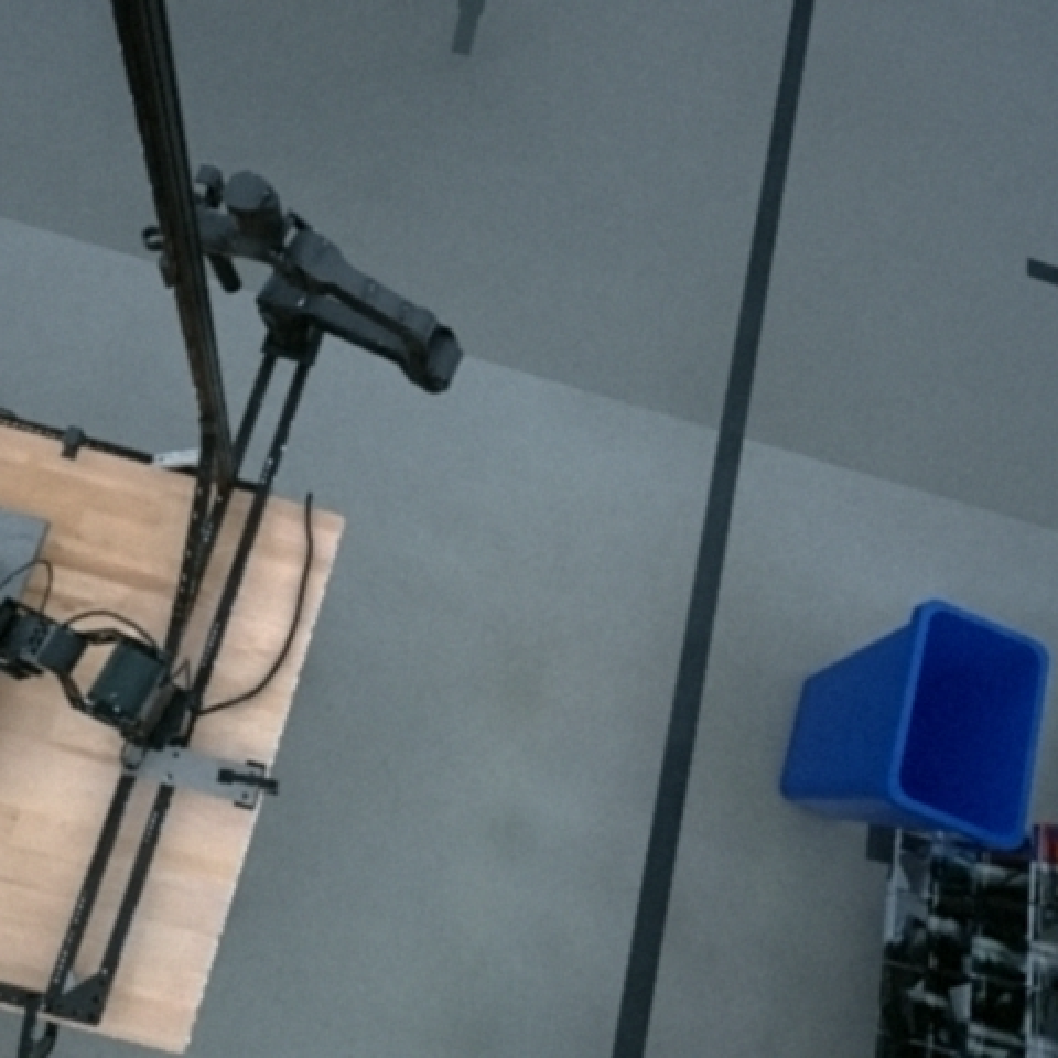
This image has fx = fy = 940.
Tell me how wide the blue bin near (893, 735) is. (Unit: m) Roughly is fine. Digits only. 0.5
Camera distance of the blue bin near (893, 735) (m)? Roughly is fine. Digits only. 1.8
